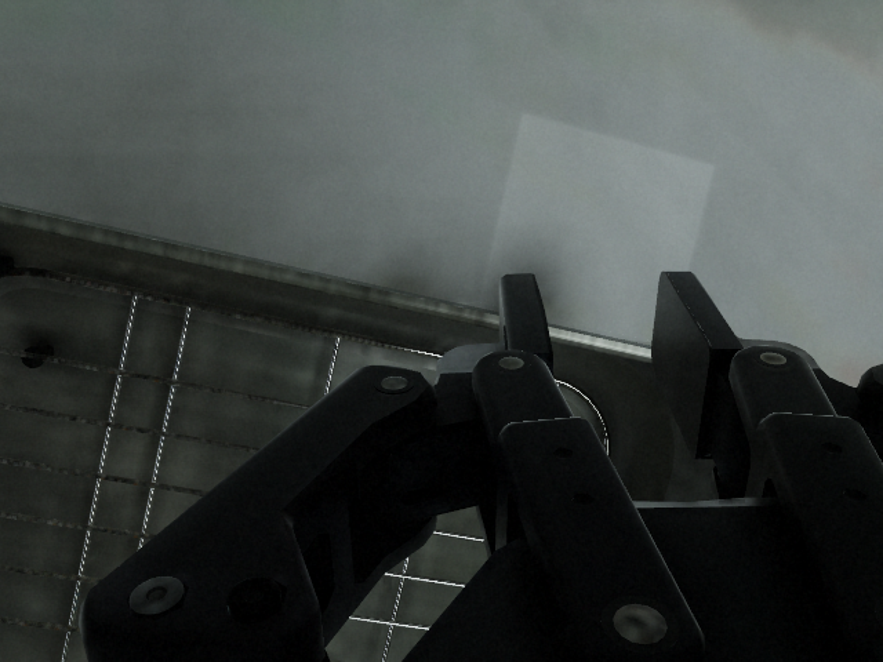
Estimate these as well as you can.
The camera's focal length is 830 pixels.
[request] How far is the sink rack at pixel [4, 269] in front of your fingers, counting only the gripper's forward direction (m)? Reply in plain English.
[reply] Counting only the direction the gripper points, the sink rack at pixel [4, 269] is ahead of the jaw tips by 0.214 m.
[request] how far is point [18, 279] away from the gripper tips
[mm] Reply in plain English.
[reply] Measured at the fingertips, my distance to point [18, 279] is 350 mm.
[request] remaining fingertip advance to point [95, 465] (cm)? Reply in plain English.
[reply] Ignoring sideways offset, point [95, 465] is ahead of the fingertips along the tool axis by 20.7 cm.
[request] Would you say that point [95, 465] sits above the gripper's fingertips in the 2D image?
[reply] No.
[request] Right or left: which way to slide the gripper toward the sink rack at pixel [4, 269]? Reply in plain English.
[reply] In the photo, the sink rack at pixel [4, 269] is found to the left of the gripper.
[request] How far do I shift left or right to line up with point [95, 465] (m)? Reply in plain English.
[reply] To be in line with point [95, 465], the fingertips should slide 0.219 m left.
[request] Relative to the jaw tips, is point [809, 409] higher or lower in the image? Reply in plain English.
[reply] Point [809, 409] is lower in the image.
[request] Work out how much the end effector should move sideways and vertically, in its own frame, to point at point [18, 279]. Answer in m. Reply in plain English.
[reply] To center point [18, 279] on the tool axis, the gripper moves 0.247 m left and 0.089 m down.
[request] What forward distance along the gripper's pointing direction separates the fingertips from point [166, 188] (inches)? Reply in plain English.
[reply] Measured along the approach axis, the fingertips are short of point [166, 188] by 1.4 in.
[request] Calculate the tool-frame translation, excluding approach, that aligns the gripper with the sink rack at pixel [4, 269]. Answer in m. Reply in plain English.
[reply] The sideways and vertical offset from the gripper's axis to the sink rack at pixel [4, 269] is 0.243 m left and 0.076 m down.
